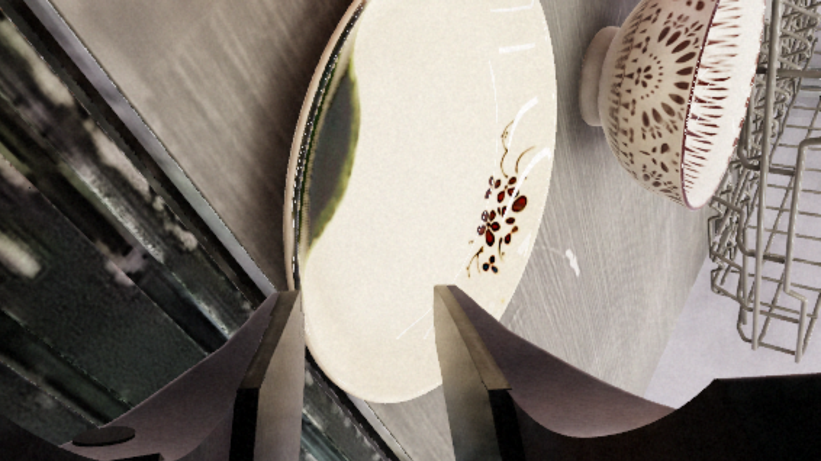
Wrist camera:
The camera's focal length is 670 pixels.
Operator: remaining fingertip advance to the white patterned bowl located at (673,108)? Measure in inches.
Robot: 5 inches.
Operator: Please report the distance between the fingertips and point (501,152). Measure in inches.
Robot: 6 inches.
Operator: fingertips to point (551,96) under 9.1 inches? (yes/no)
Robot: Yes.
Operator: Relative to where the hand is now, is the white patterned bowl left or right?
Robot: Right.
Operator: left or right of the jaws: point (76,47)
Robot: Left.
